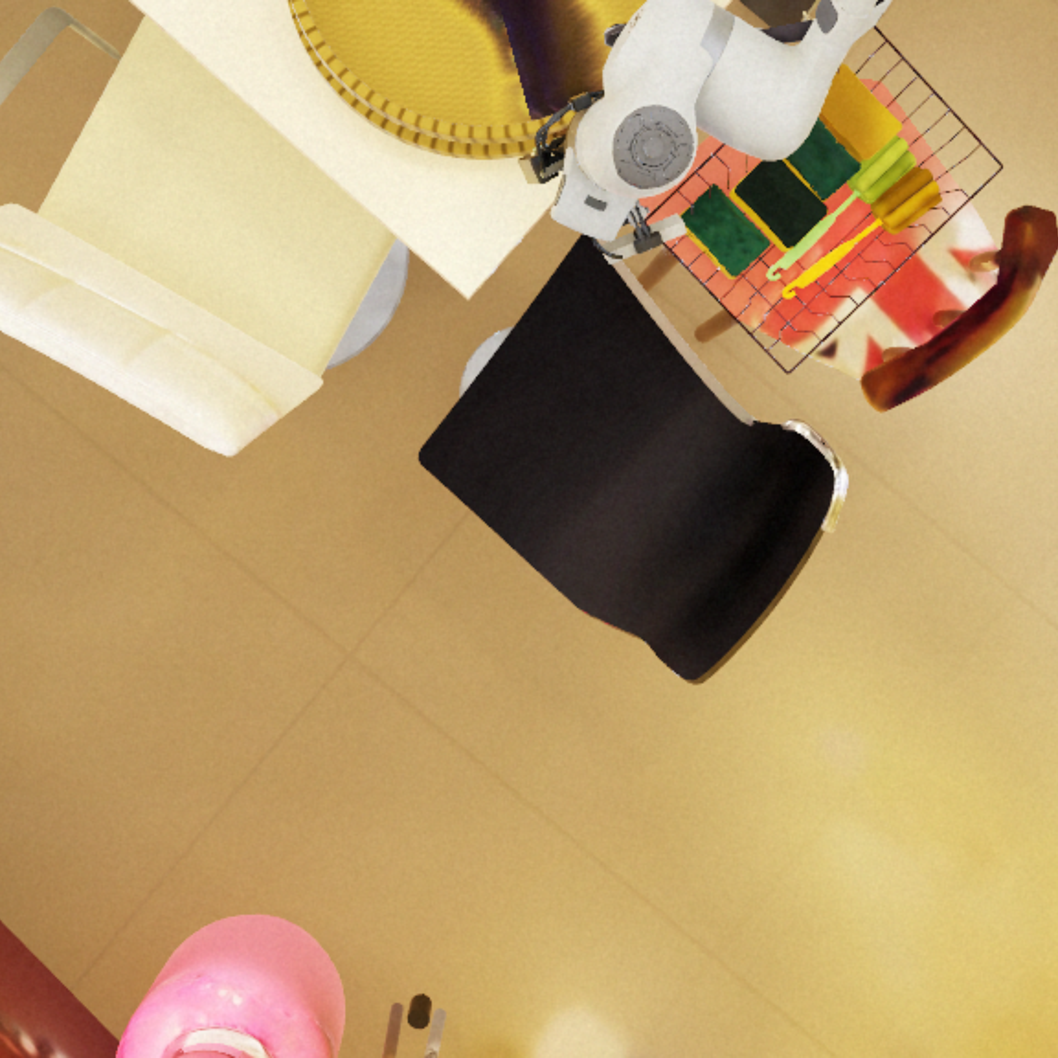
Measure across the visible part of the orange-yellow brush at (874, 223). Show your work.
Physical span ≈ 23.2 cm
Edge pixels: (782, 293), (933, 180)
Span in the image = √((933 - 782)² + (293 - 180)²) = 189 px
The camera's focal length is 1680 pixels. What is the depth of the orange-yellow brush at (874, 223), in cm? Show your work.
Distance from the camera = focal length × physical span / span in the image = 1680 × 23.2 / 189 = 206.2 cm
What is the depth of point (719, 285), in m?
2.15
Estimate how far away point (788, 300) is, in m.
2.15
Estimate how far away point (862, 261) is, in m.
2.15
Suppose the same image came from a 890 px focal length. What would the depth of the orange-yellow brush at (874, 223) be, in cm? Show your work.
Distance from the camera = focal length × physical span / span in the image = 890 × 23.2 / 189 = 109.2 cm
